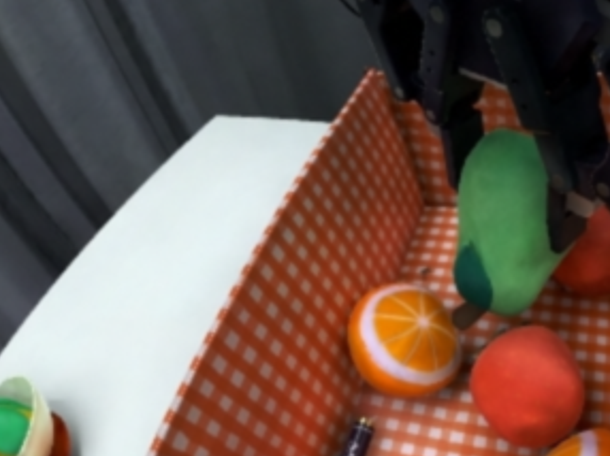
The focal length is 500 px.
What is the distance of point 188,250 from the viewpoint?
385 mm

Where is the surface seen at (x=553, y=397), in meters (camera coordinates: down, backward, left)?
(0.063, -0.162, -0.093)

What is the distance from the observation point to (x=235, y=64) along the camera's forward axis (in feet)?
4.099

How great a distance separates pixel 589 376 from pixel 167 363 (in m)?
0.251

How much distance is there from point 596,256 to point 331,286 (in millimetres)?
131

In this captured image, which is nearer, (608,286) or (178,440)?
(178,440)

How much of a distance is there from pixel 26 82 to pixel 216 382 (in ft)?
2.978

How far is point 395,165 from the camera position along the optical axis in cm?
28.7

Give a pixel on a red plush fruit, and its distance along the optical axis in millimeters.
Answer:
[508,373], 173 millimeters

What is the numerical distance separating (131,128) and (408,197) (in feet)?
2.843

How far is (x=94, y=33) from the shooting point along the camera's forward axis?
2.958 feet

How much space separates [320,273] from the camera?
224 millimetres

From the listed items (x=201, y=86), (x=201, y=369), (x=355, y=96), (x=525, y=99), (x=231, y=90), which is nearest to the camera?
(x=525, y=99)

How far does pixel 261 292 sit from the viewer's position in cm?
19.4

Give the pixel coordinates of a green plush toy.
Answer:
(493, 282)

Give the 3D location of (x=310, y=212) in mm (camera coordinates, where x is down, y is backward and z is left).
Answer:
(-7, -225, -2)

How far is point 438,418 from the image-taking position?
0.696ft

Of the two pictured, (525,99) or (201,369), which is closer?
(525,99)

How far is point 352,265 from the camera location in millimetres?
244
